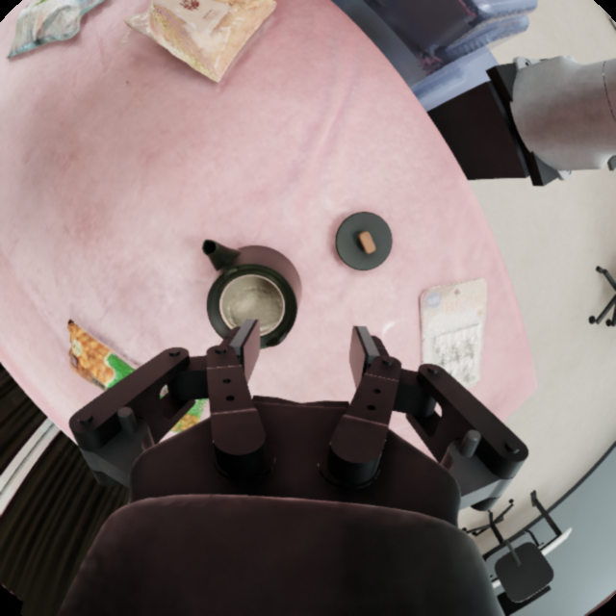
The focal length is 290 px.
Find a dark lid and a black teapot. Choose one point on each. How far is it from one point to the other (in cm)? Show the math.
Dark lid: pixel (353, 236), depth ≈ 28.0 cm
Black teapot: pixel (235, 295), depth ≈ 29.7 cm
Difference across the image ≈ 13.5 cm
Depth difference = 29.7 − 28.0 = 1.7 cm
Distance = √(difference across the image² + depth difference²) = √(13.5² + 1.7²) = 13.6 cm
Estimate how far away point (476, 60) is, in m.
0.498
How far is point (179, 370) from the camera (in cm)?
10.1
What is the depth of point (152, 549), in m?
0.020
